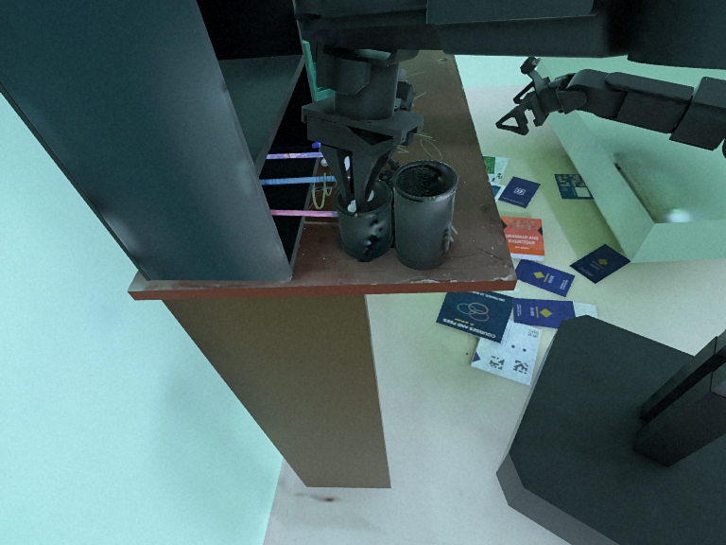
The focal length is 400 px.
the black pen holder at (409, 230) z-depth: 0.404 m
the white booklet at (525, 345) z-depth: 1.524 m
the surface at (574, 14) z-depth: 0.129 m
the surface at (518, 370) z-depth: 1.462 m
